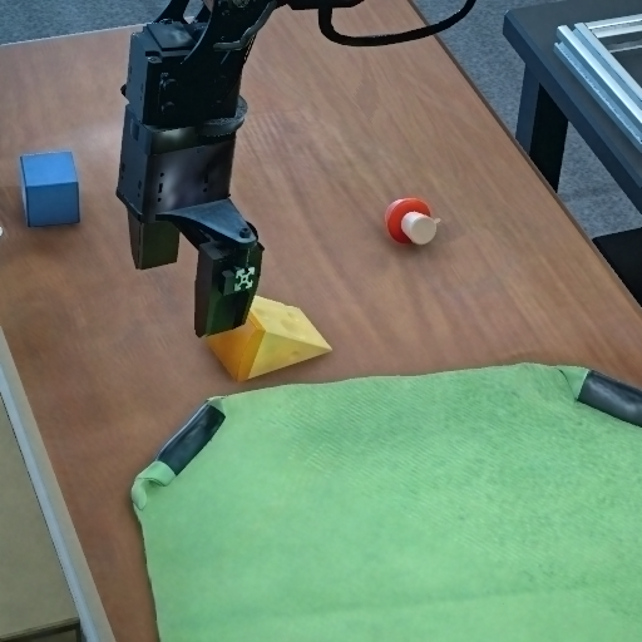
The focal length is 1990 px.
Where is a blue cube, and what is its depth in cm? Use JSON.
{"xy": [44, 187], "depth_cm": 107.7}
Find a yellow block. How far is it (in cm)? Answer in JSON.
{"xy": [261, 346], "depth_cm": 100.0}
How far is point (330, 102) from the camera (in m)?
1.197
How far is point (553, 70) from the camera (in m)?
1.326
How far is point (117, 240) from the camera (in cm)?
108.9
